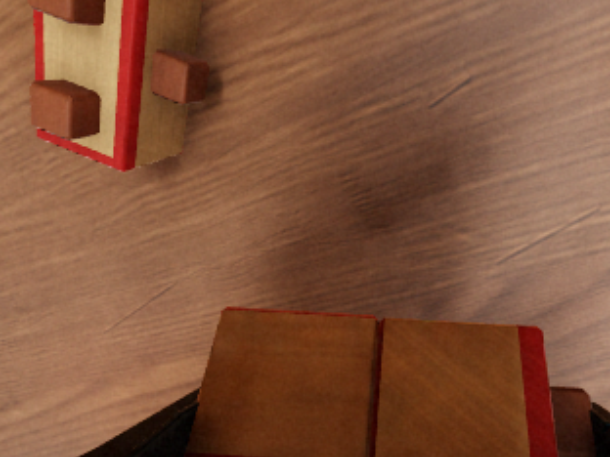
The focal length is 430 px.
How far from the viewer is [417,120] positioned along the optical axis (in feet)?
0.47

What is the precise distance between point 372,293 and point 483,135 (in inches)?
2.98

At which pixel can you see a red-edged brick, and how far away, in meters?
[88, 30], 0.139 meters

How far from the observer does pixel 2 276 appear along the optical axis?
0.800 ft

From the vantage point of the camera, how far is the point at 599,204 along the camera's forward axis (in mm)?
131

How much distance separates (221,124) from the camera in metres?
0.17

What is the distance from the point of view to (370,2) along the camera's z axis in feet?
0.45

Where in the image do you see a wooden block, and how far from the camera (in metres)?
(450,407), 0.071 metres

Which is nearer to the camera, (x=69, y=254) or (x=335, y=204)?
(x=335, y=204)

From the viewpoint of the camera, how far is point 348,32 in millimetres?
143

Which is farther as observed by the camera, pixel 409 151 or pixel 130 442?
pixel 409 151

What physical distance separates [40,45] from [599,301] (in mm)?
200

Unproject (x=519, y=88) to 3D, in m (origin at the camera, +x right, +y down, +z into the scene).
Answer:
(0.069, -0.044, 0.129)

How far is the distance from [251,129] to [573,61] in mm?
111

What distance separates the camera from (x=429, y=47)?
0.443 ft

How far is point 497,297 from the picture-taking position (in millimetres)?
155

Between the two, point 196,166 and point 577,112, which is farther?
point 196,166

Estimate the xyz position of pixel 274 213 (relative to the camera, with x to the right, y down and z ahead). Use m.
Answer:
(-0.008, -0.005, 0.177)

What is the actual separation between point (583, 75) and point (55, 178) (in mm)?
207
